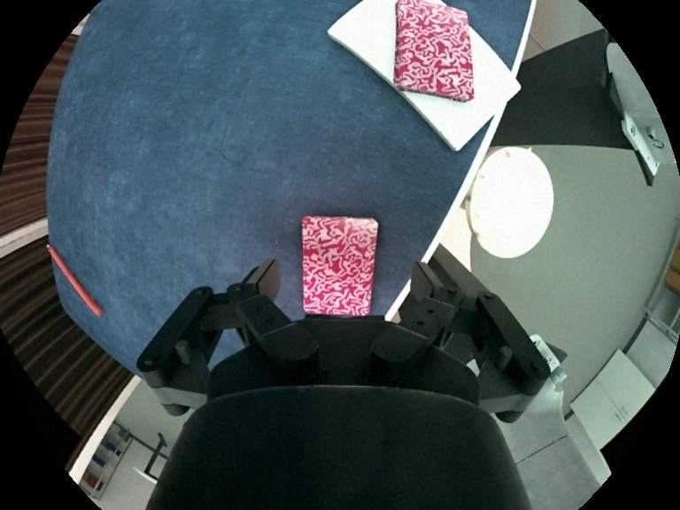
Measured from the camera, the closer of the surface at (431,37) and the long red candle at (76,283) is the surface at (431,37).
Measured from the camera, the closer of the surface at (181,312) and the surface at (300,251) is the surface at (181,312).
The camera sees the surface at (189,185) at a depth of 18 cm.
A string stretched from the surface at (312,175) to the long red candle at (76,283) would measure 45 cm.
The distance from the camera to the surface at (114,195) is 19 cm.
